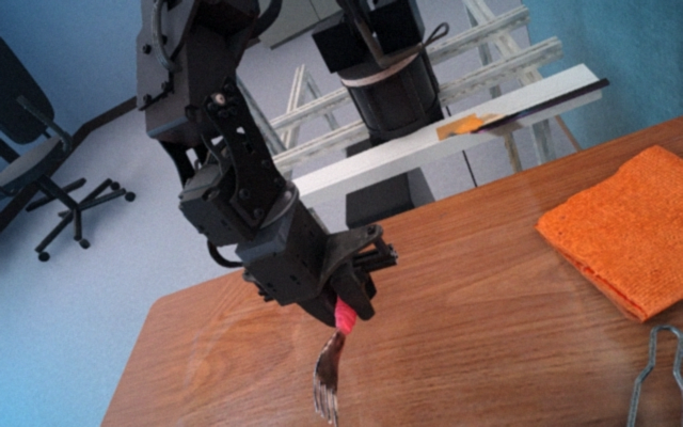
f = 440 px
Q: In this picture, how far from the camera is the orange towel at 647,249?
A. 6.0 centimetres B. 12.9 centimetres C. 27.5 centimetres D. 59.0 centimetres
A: C.
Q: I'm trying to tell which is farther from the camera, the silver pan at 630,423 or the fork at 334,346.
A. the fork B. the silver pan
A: A.
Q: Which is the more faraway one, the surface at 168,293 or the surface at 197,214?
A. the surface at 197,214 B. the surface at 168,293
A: B.
